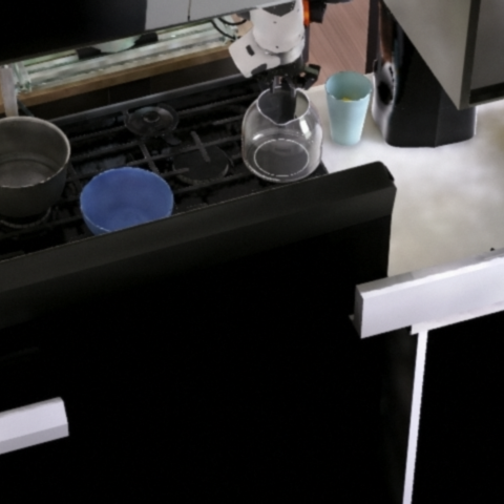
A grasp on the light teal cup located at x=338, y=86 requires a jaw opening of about 0.07 m.
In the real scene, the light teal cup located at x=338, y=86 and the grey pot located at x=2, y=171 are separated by 0.66 m, point to point.
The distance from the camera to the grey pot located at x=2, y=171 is 4.15 m.
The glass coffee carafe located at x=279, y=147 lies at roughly 4.05 m from the camera.
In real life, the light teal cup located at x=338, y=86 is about 0.14 m long.
